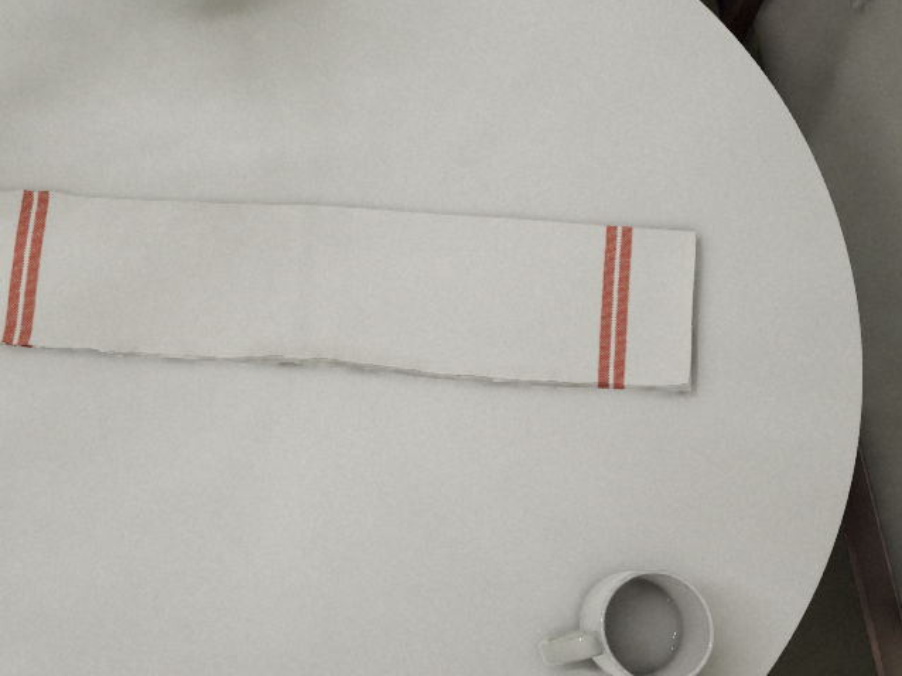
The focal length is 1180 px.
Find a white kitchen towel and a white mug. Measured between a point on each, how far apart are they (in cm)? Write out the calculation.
White kitchen towel: at (103, 277), depth ~ 103.1 cm
White mug: at (624, 615), depth ~ 93.5 cm
Offset in the image plane ~ 50.7 cm
Depth offset = 103.1 - 93.5 = 9.6 cm
Total distance = sqrt(offset in the image plane**2 + depth offset**2) = sqrt(50.7**2 + 9.6**2) = 51.6 cm
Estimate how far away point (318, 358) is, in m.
1.006
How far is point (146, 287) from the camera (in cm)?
102.8
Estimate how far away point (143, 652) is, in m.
0.949
